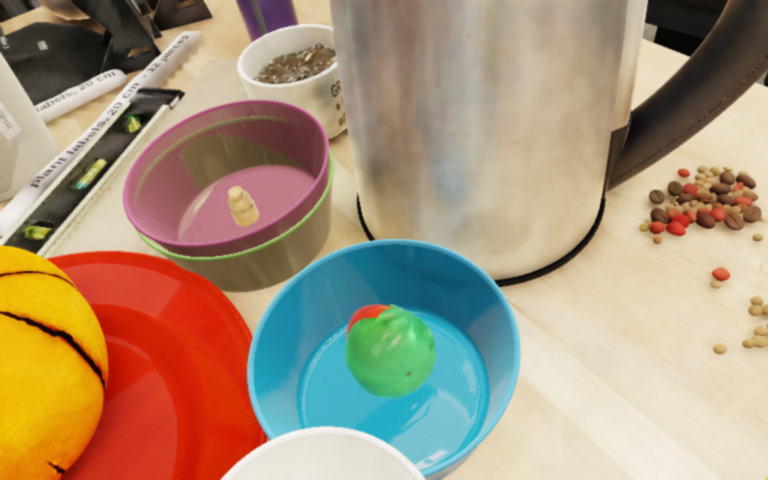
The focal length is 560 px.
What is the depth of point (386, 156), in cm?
27.0
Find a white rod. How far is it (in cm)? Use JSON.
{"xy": [68, 99], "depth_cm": 48.3}
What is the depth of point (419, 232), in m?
0.295
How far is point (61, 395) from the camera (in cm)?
22.9
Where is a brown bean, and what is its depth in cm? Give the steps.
Pixel: (731, 214)
Edges: (725, 218), (760, 216)
Size in pixels = √((760 − 725)² + (218 − 216)²) = 35 px
True size ≈ 1.9 cm
Depth = focal length × true size ÷ size in pixels = 560 × 1.9 ÷ 35 = 30.4 cm
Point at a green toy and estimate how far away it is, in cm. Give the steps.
Pixel: (390, 339)
Edges: (390, 304), (390, 399)
Size in pixels = 399 − 304 = 95 px
True size ≈ 4.4 cm
Depth = focal length × true size ÷ size in pixels = 560 × 4.4 ÷ 95 = 25.9 cm
